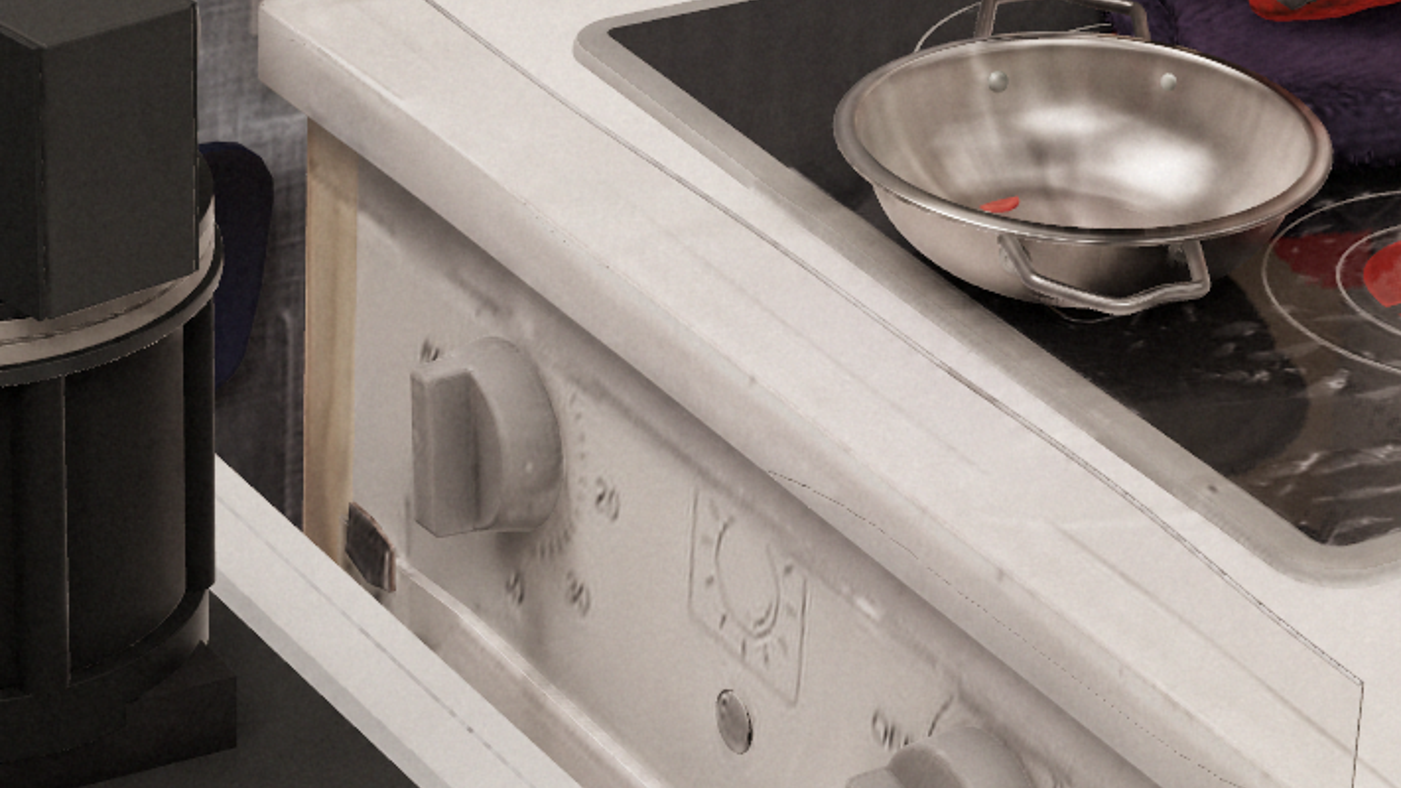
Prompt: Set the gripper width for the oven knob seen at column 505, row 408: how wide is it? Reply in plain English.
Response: 0.033 metres, roughly.

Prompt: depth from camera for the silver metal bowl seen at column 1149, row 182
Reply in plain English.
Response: The silver metal bowl seen at column 1149, row 182 sits about 1.189 metres away.

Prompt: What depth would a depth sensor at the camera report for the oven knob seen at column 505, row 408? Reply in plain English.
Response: Depth: 1.209 metres.

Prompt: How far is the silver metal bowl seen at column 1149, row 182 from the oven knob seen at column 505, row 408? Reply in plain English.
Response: Straight line: 0.143 metres.

